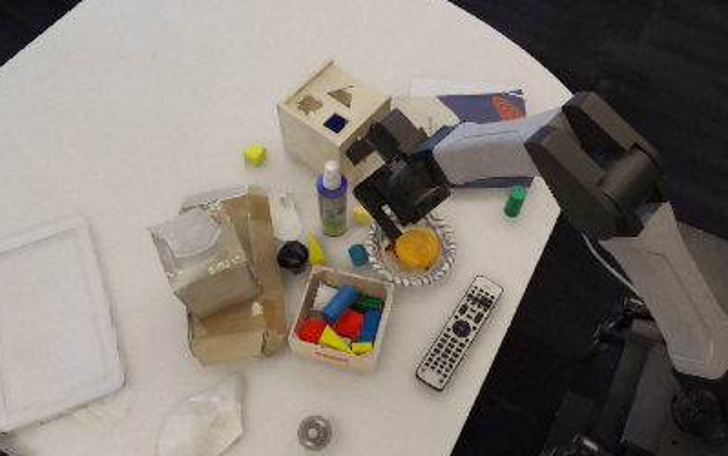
Range to the crumpled paper @ (216,422)?
A) 101.1 centimeters
B) 61.9 centimeters

A)

Guess how far the point at (546,354) is from the lens.
A) 864.0 centimeters
B) 400.5 centimeters
C) 185.6 centimeters

C)

Can you tell how far the white plastic lid @ (50,290) is from the camera?
A) 475.1 centimeters
B) 112.5 centimeters
C) 231.2 centimeters

B)

